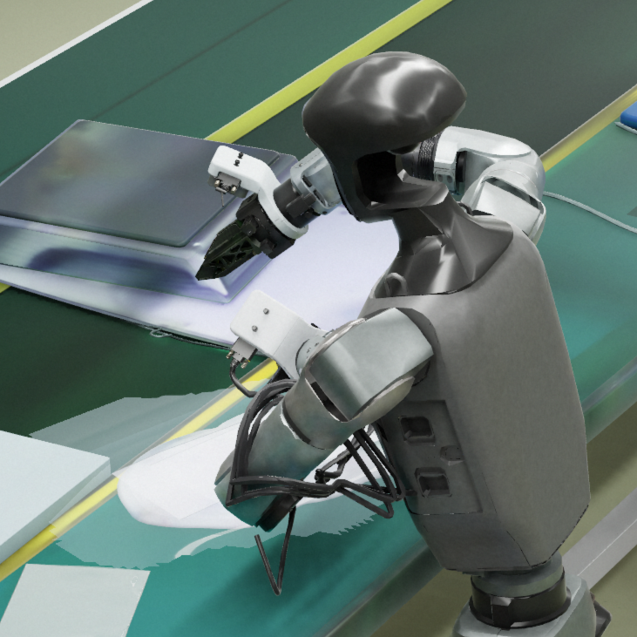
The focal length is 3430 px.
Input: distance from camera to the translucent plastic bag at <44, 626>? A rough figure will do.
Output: about 3.1 m
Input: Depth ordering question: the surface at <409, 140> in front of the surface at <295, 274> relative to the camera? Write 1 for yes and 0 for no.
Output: 1
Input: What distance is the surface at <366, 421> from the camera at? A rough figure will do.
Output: about 3.0 m
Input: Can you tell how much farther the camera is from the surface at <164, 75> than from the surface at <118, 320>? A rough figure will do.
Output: about 0.6 m
